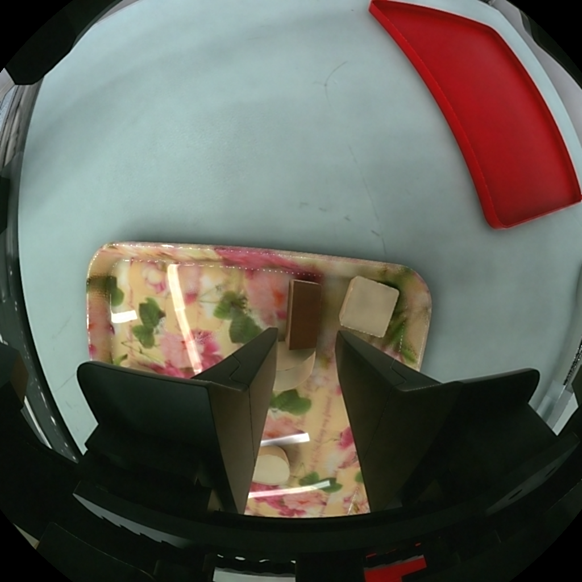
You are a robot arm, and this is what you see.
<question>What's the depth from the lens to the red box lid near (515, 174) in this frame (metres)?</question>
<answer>The camera is 0.139 meters from the red box lid near (515, 174).</answer>
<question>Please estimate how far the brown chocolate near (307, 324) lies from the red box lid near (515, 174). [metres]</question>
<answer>Somewhere around 0.223 meters.</answer>
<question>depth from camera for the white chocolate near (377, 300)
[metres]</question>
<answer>0.128 meters.</answer>
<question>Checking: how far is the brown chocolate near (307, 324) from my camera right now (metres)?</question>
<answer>Somewhere near 0.122 meters.</answer>
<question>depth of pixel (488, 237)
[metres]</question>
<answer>The camera is 0.145 meters from pixel (488, 237).</answer>
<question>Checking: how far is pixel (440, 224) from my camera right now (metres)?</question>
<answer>Somewhere near 0.143 meters.</answer>
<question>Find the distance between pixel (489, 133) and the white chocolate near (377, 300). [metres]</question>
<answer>Around 0.187 meters.</answer>
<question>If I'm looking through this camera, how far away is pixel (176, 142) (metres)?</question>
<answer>About 0.136 meters from the camera.</answer>
